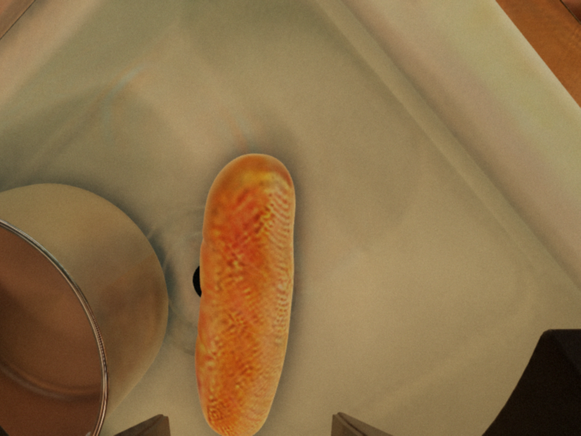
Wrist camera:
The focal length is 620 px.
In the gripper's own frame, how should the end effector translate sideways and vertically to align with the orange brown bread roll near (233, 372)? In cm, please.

Left 0.5 cm, then down 2.8 cm.

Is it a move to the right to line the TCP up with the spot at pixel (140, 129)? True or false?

False.

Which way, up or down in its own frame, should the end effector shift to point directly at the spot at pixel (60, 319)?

Down.

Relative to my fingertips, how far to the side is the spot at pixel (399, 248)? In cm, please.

Right 5.3 cm.

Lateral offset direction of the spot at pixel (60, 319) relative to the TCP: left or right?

Left.

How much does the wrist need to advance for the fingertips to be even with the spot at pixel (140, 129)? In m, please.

Approx. 0.108 m.

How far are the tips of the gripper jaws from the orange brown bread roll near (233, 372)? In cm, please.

Approx. 5.4 cm.

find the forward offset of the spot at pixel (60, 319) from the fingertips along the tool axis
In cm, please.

Approx. 8.6 cm.

